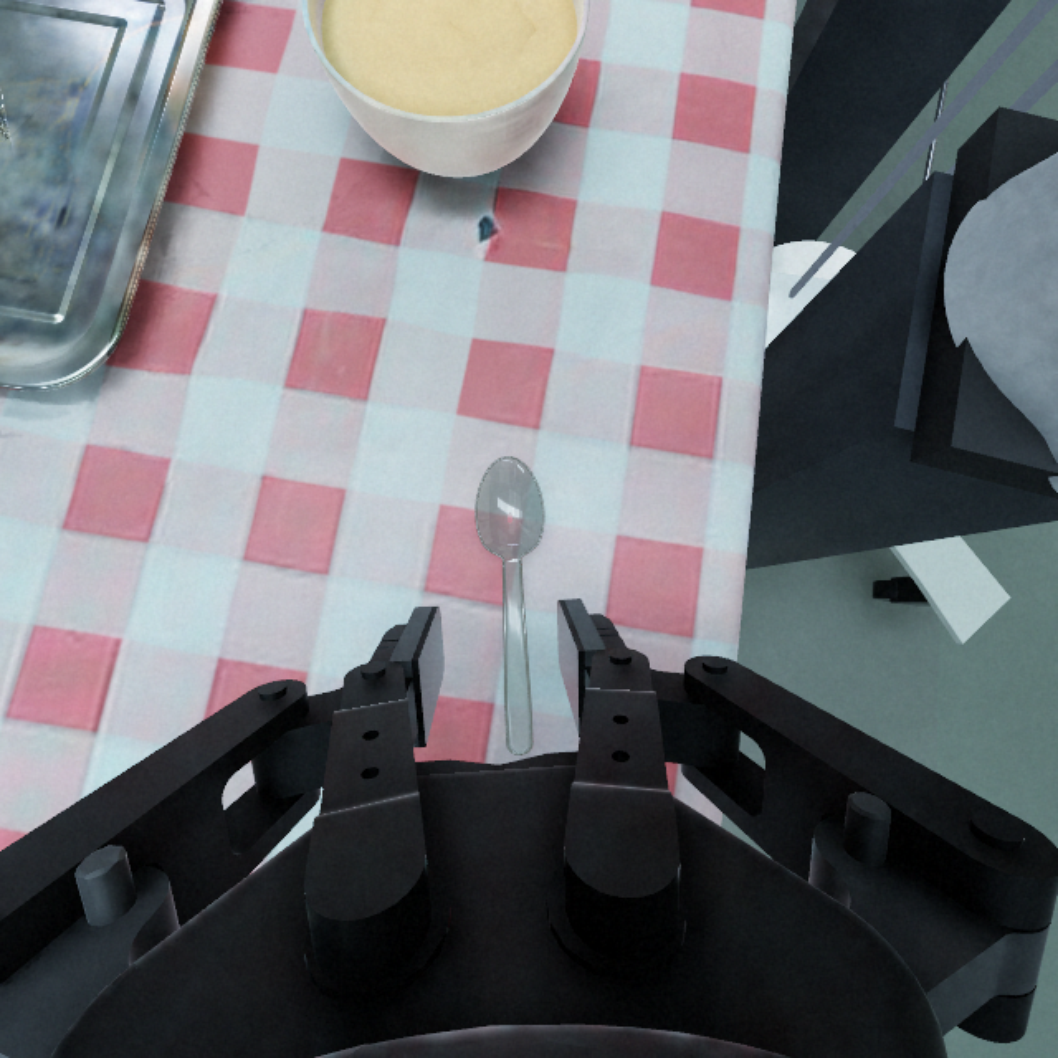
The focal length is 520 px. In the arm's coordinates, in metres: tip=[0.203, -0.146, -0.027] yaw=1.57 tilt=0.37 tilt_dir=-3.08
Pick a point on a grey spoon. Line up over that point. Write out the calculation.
Grey spoon: pixel (524, 501)
Where the gripper would land: (506, 630)
Gap right in the picture ≈ 0.010 m
Gap up in the picture ≈ 0.056 m
Picture right, in the arm's axes = (cos(yaw), sin(yaw)) = (cos(1.57), sin(1.57)) = (0.001, 1.000)
Picture up, in the arm's axes = (-sin(yaw), cos(yaw)) = (-1.000, 0.001)
Move = gap right * picture right + gap up * picture up = 0.010 * (0.001, 1.000) + 0.056 * (-1.000, 0.001) = (-0.056, 0.010) m
Target = tip + move = (0.203, -0.146) + (-0.056, 0.010) = (0.147, -0.136) m
Length of the move = sqrt((-0.056)^2 + 0.010^2) = 0.057 m
Lined up before moving (within 0.02 m)? 0.057 >= 0.02, so no
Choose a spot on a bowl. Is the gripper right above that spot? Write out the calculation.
Bowl: pixel (500, 128)
Where the gripper would land: (506, 630)
Gap right in the picture ≈ 0.007 m
Gap up in the picture ≈ 0.199 m
Picture right, in the arm's axes = (cos(yaw), sin(yaw)) = (cos(1.57), sin(1.57)) = (0.001, 1.000)
Picture up, in the arm's axes = (-sin(yaw), cos(yaw)) = (-1.000, 0.001)
Move = gap right * picture right + gap up * picture up = 0.007 * (0.001, 1.000) + 0.199 * (-1.000, 0.001) = (-0.199, 0.007) m
Target = tip + move = (0.203, -0.146) + (-0.199, 0.007) = (0.004, -0.139) m
Length of the move = sqrt((-0.199)^2 + 0.007^2) = 0.199 m
Lined up (within 0.02 m)? 0.199 >= 0.02, so no
